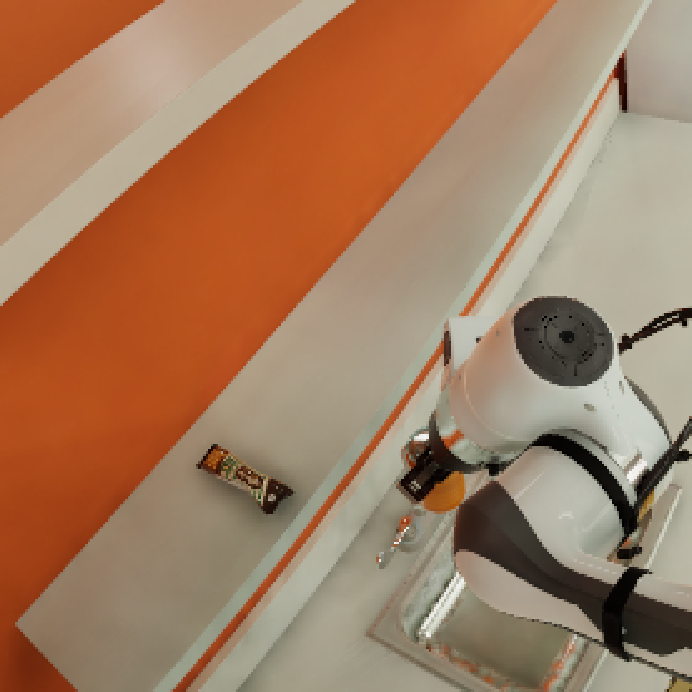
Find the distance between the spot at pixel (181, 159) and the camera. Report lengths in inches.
27.7 inches.
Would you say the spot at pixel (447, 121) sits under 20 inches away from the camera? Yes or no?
No.
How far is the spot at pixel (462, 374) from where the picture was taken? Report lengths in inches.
21.4 inches.
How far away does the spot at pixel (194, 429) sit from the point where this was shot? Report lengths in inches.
32.6 inches.
